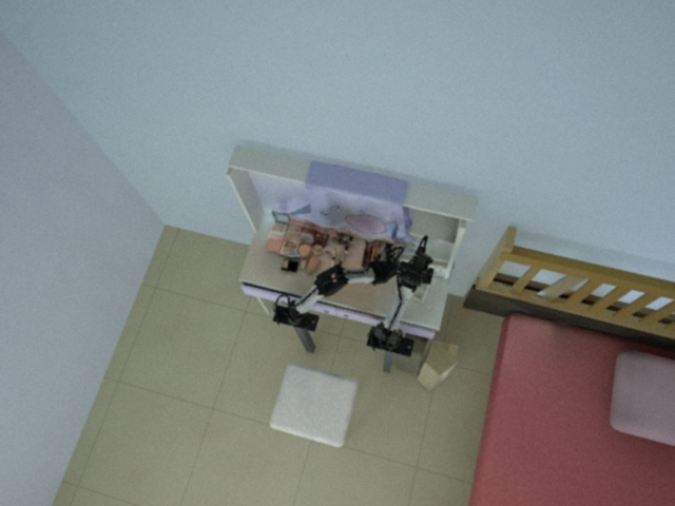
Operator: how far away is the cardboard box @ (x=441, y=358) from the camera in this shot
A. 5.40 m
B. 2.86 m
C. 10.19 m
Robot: B
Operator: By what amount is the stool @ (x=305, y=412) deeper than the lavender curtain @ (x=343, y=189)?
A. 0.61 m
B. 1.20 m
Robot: A
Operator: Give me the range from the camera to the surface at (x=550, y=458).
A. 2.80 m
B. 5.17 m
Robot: A
